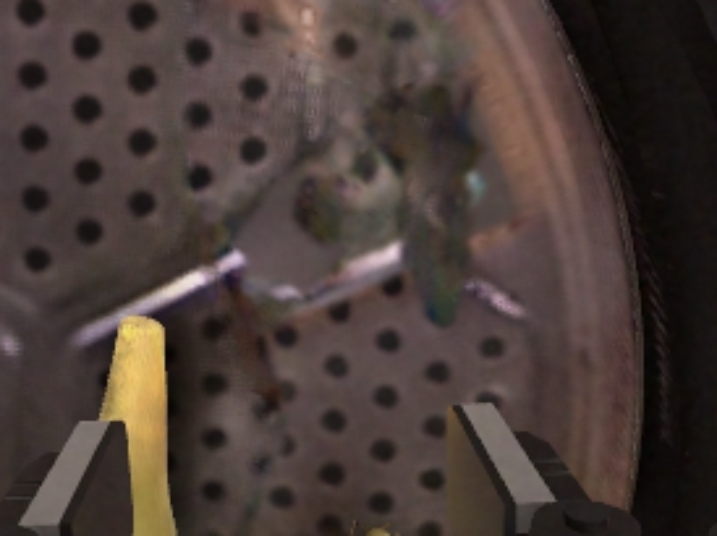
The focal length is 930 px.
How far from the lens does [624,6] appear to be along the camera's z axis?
0.23m

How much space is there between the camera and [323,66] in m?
0.24

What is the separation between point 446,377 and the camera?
0.875 ft

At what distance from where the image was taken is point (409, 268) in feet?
0.85

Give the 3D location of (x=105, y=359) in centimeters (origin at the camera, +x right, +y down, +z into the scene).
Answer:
(-7.2, 2.6, 26.0)

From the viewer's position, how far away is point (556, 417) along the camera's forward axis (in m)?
0.27

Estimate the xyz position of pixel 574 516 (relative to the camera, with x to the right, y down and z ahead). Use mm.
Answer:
(24, 28, 108)

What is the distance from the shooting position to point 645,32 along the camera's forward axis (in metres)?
0.22

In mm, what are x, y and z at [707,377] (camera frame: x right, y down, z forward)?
(93, 29, 254)

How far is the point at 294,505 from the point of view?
0.27 metres

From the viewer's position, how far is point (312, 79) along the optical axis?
24.4 cm

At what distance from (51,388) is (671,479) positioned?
0.18 metres

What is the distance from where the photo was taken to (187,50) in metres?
0.24
